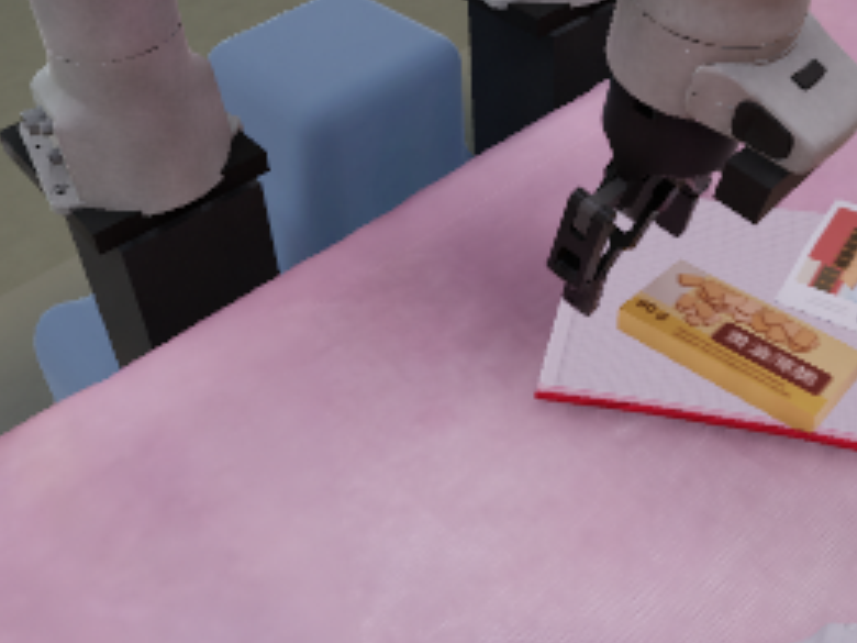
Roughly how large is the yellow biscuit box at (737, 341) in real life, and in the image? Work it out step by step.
True size ~ 15.8 cm
Endpoints: (641, 290), (843, 398)
Size in pixels = sqrt((843 - 641)**2 + (398 - 290)**2) = 229 px
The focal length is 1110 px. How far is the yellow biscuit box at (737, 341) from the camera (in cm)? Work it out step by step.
Distance = focal length * true size / size in pixels = 1110 * 15.8 / 229 = 76.6 cm
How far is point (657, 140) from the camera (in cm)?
55.9
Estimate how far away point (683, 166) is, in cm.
56.8
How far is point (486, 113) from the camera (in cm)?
131.9
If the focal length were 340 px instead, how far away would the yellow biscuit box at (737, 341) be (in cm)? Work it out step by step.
Distance = focal length * true size / size in pixels = 340 * 15.8 / 229 = 23.5 cm
